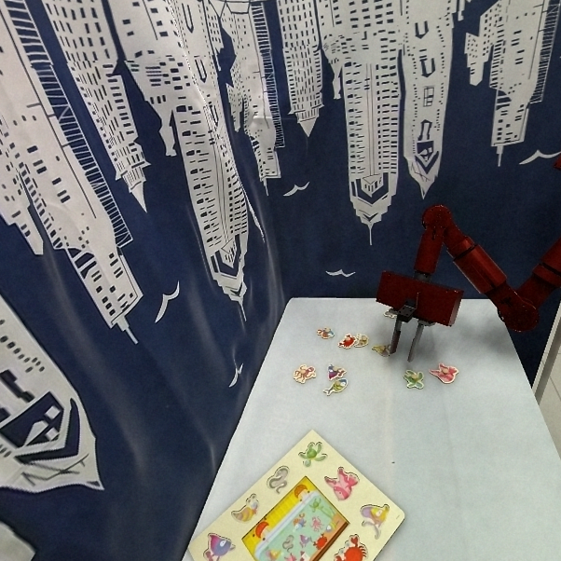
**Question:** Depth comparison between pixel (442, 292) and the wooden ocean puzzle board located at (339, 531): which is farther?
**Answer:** Pixel (442, 292).

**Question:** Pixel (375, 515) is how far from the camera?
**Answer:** 56.2 cm.

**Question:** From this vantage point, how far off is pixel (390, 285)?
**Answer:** 75.4 cm.

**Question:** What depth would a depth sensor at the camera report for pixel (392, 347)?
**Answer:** 76.9 cm.

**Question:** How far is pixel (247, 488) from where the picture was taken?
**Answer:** 63.9 cm.

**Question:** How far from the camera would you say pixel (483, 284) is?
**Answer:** 69.6 cm.

